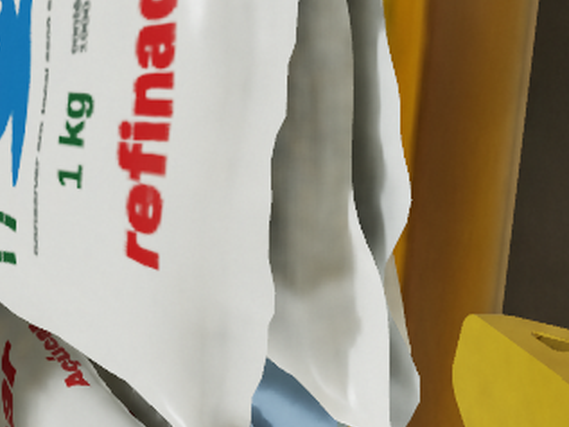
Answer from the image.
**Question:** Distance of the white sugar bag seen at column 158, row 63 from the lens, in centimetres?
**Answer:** about 13.2 centimetres

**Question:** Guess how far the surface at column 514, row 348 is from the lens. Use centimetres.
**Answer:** about 9.0 centimetres

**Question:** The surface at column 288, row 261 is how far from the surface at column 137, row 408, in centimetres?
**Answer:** about 13.6 centimetres

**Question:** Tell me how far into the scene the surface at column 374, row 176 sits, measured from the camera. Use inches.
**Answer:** about 6.1 inches

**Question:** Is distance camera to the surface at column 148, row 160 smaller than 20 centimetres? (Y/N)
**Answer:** Y

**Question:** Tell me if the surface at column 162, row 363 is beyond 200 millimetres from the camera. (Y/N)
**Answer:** N

